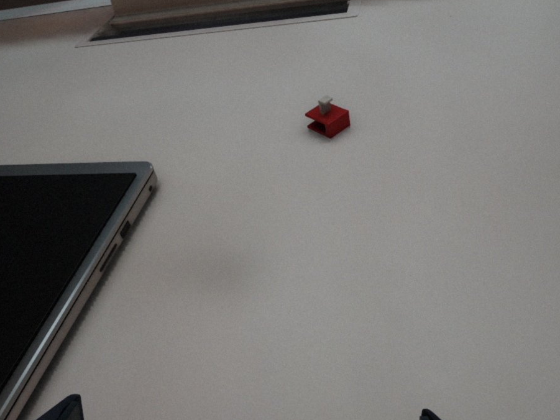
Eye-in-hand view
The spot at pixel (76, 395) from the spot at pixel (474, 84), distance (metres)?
0.412
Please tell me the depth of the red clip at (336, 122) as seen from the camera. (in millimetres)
403
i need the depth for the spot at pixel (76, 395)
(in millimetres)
103
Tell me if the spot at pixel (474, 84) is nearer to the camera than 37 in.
Yep
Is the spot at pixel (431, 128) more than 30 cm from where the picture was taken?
Yep
